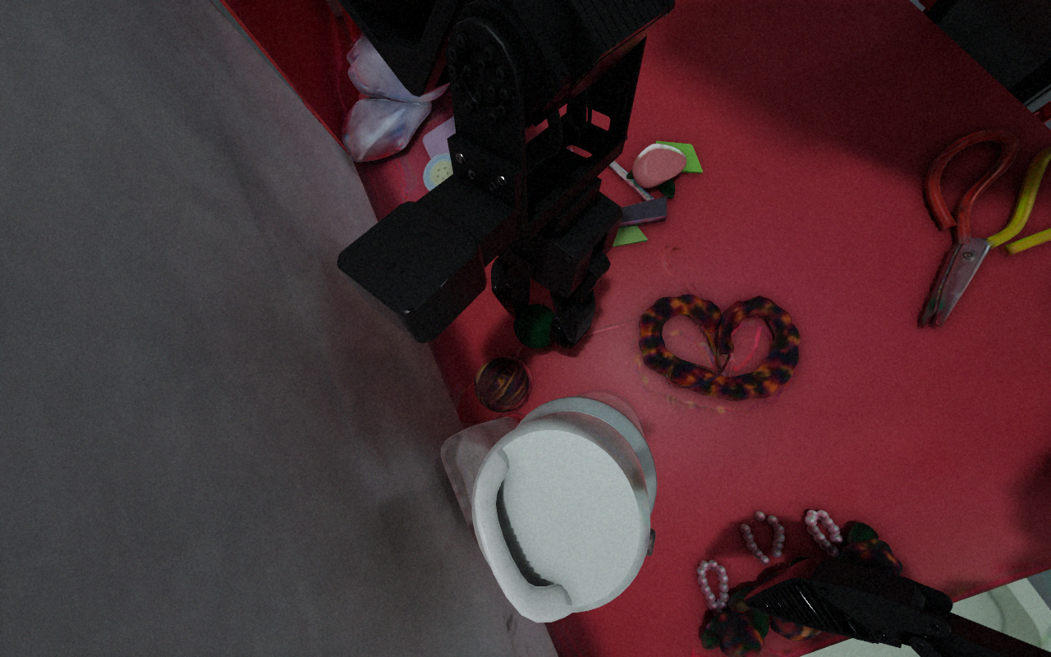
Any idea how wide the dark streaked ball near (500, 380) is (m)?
roughly 0.06m
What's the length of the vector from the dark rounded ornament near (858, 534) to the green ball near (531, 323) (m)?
roughly 0.33m
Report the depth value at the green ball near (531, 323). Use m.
roughly 0.35m
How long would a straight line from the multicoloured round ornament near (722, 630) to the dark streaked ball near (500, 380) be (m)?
roughly 0.29m
